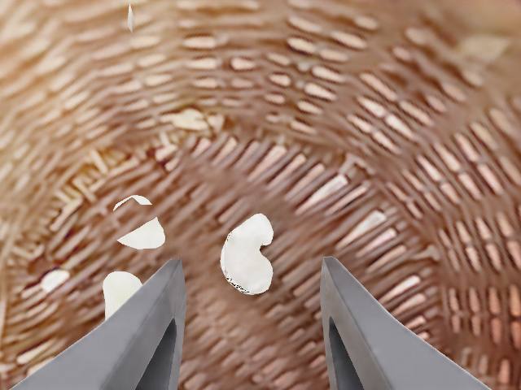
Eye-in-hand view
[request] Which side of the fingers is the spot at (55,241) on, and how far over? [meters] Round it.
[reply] 0.06m left
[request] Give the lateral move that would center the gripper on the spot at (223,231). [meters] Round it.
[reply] 0.01m left
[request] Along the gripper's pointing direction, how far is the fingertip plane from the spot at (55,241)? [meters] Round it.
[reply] 0.02m
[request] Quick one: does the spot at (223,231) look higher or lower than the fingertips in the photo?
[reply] higher
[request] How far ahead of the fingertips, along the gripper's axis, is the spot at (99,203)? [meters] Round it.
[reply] 0.02m
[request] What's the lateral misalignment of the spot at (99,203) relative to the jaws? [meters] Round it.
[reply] 0.05m left
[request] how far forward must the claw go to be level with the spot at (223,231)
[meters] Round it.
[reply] 0.02m
